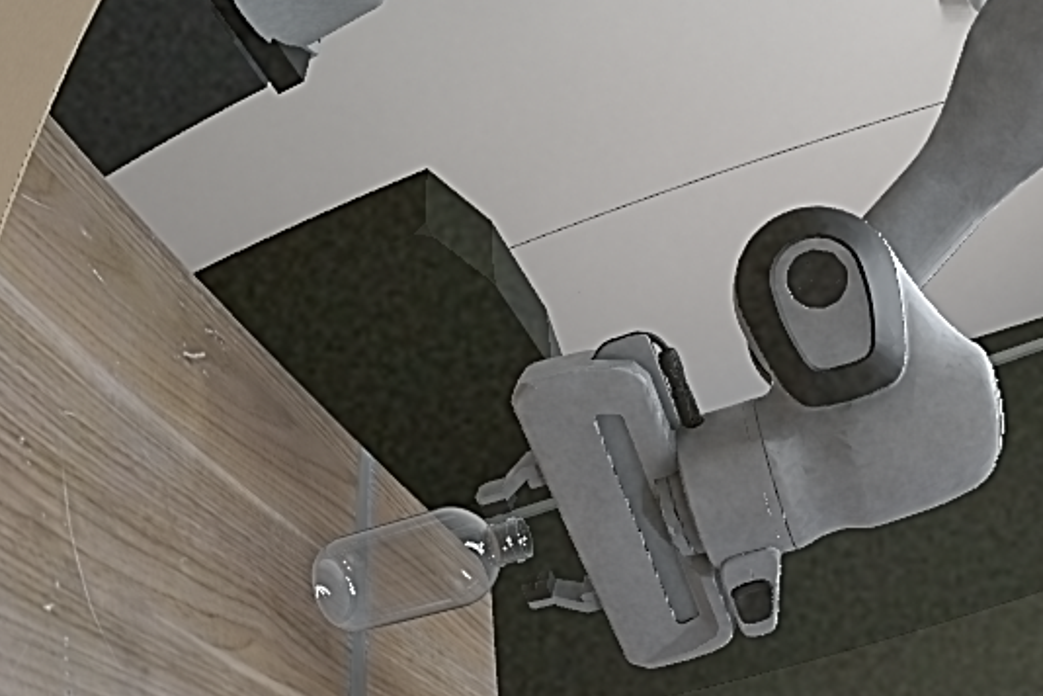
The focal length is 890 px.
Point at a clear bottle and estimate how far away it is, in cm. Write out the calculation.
Position in the image: (444, 554)
Endpoints: (314, 591), (531, 537)
Size in pixels = √((531 − 314)² + (591 − 537)²) = 224 px
Real size ≈ 13.9 cm
Depth = focal length × real size / size in pixels = 890 × 13.9 / 224 = 55.2 cm
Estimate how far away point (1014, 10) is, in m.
0.443
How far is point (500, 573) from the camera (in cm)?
216.2
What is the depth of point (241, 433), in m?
0.501
